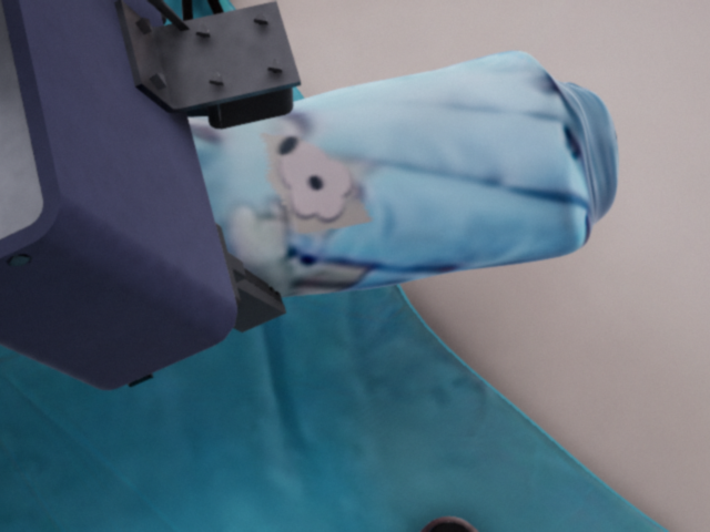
the depth at the spot at pixel (x=165, y=365)?
0.398 m
If you measured straight from the spot at pixel (x=391, y=9) to the spot at pixel (x=165, y=365) with a ruler, what would you get?
0.297 m
How much distance separates the camera from the spot at pixel (x=429, y=19)?
0.653 m
i need the depth for the spot at pixel (x=693, y=8)
0.666 m
Can you tell me whether the spot at pixel (x=251, y=61) or the spot at pixel (x=88, y=111) is closer to the camera?
the spot at pixel (x=88, y=111)
